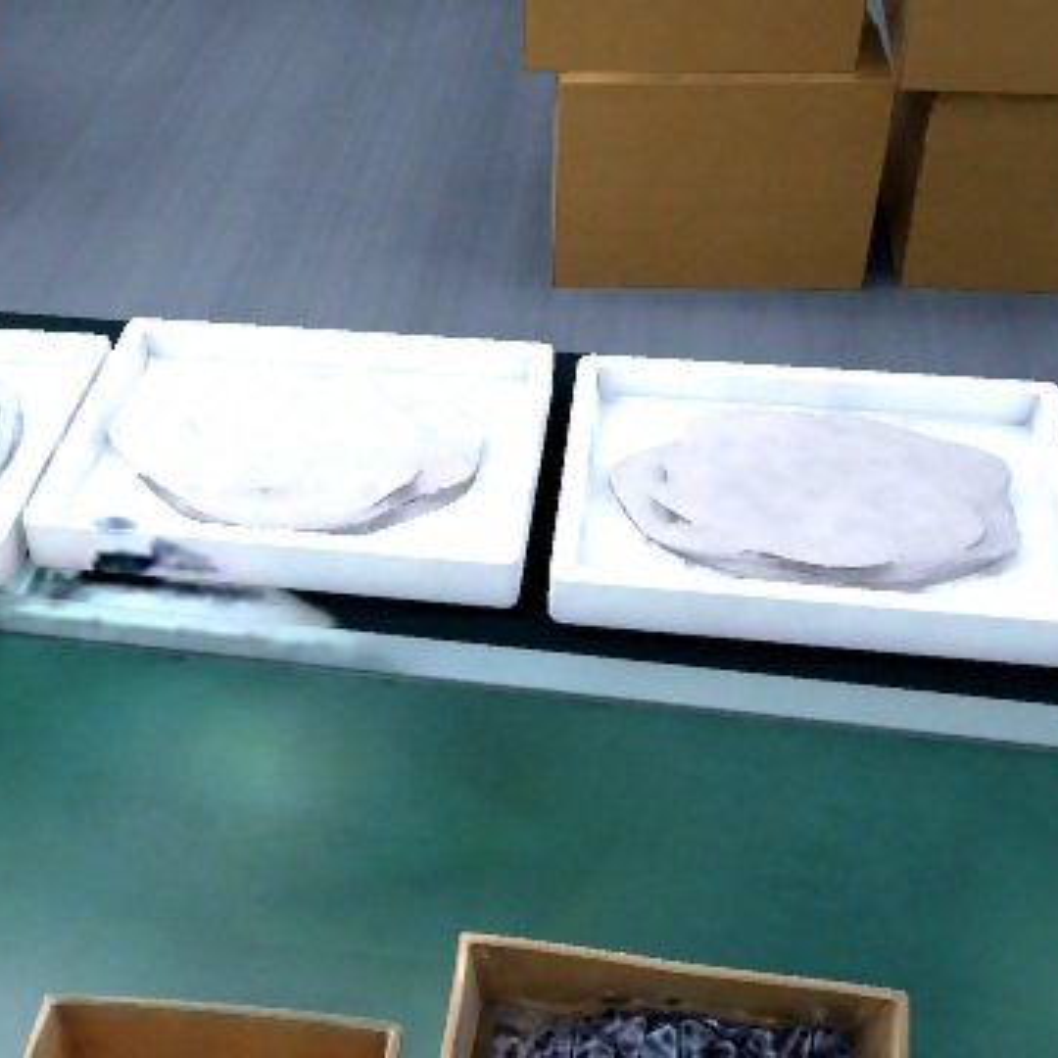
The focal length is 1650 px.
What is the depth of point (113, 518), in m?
1.26
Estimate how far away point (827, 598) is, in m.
1.15
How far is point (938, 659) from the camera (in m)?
1.16
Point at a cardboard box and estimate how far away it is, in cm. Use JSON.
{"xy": [592, 974], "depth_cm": 83.1}
